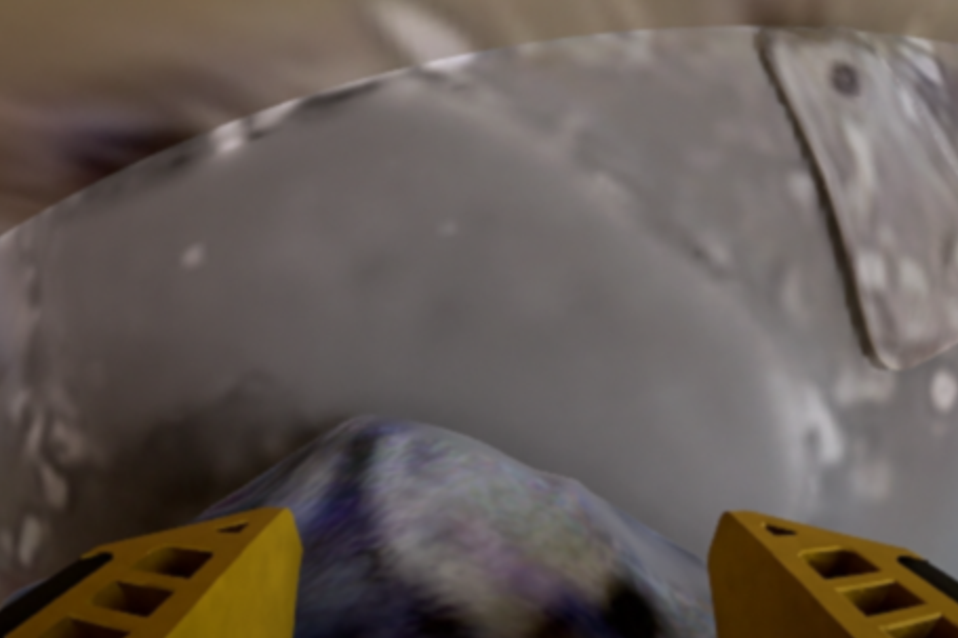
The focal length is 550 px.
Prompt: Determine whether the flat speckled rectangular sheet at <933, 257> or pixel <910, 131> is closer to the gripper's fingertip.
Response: flat speckled rectangular sheet

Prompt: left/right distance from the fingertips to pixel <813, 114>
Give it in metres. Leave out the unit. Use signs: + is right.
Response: 0.116

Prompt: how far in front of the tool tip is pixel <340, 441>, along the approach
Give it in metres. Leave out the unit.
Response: 0.032

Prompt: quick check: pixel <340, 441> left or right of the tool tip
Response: left

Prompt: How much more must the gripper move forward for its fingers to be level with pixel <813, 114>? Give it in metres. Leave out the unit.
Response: 0.125

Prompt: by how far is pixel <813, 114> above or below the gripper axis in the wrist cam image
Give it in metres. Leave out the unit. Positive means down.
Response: -0.077

